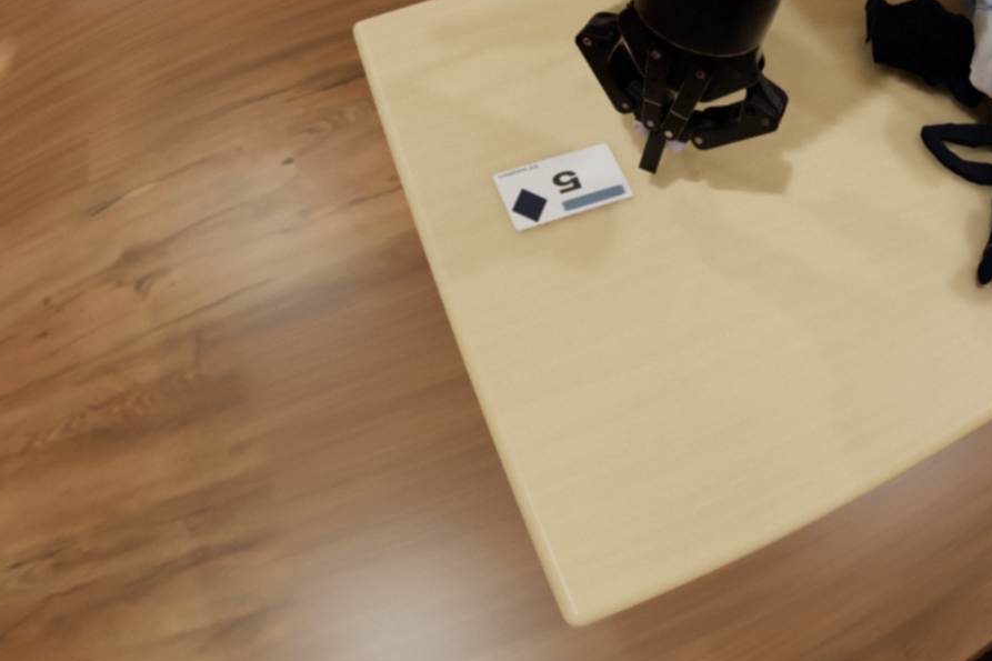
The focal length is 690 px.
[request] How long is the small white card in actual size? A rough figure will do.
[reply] It's 8 centimetres long.
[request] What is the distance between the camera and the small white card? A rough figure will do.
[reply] Roughly 47 centimetres.
